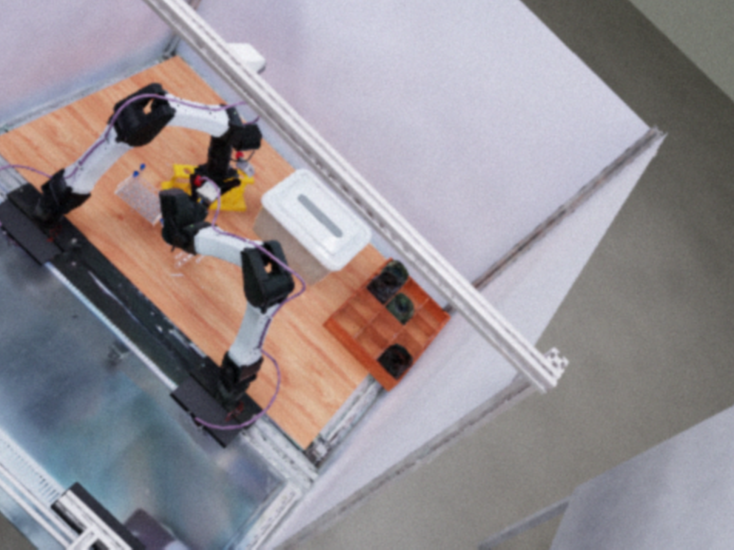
the wooden compartment tray at x=364, y=330 to the white lidded storage box at x=333, y=248 straight line (cm)	27
estimated width of the white lidded storage box at x=333, y=248 (cm)	29
the white lidded storage box at x=333, y=248 z distance from camera (cm)	226
